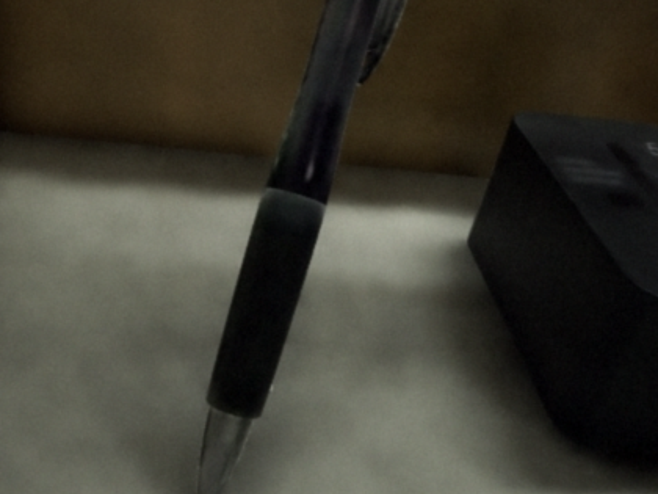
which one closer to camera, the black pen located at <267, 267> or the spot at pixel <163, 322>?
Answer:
black pen located at <267, 267>
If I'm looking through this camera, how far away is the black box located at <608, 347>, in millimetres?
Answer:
142
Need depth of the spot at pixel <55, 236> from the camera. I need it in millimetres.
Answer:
177
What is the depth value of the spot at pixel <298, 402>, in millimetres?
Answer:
150
